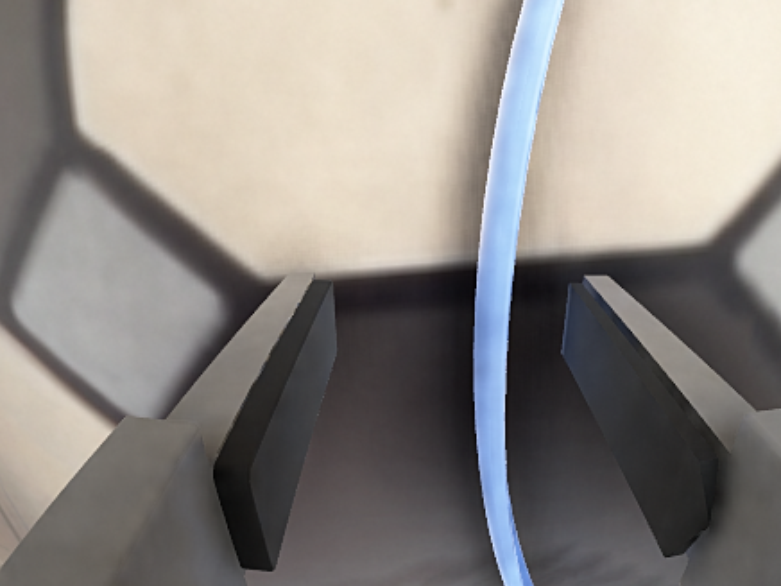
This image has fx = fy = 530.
Q1. Is the gripper going to be short of point x=6, y=88 even after moving 2.4 centimeters in the direction it points?
A1. no

Q2. Give me the in-plane correction for aiming the gripper at point x=6, y=88. Give it in centimeters.
A2. 8.6 centimeters to the left; 4.4 centimeters up

Q3. State the distance between the gripper fingertips and point x=99, y=25. Give it in centimeters.
A3. 8.1 centimeters

